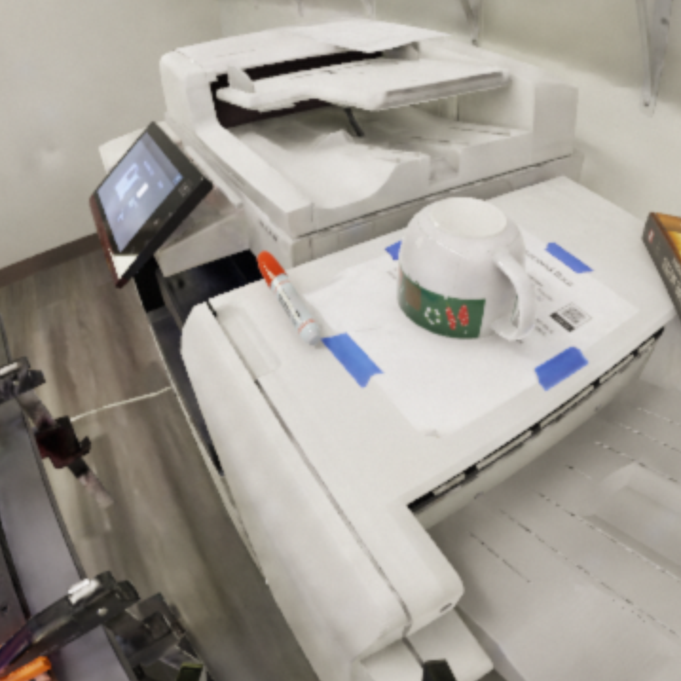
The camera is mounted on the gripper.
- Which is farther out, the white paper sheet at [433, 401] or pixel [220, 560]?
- Pixel [220, 560].
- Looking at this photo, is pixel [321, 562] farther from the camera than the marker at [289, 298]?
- No.
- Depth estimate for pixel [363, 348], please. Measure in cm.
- Approximately 43.2 cm.
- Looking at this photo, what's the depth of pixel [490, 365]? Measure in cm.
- Approximately 41.4 cm.
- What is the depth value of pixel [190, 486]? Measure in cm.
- Approximately 143.1 cm.
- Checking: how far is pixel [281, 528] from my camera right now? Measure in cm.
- Approximately 34.9 cm.
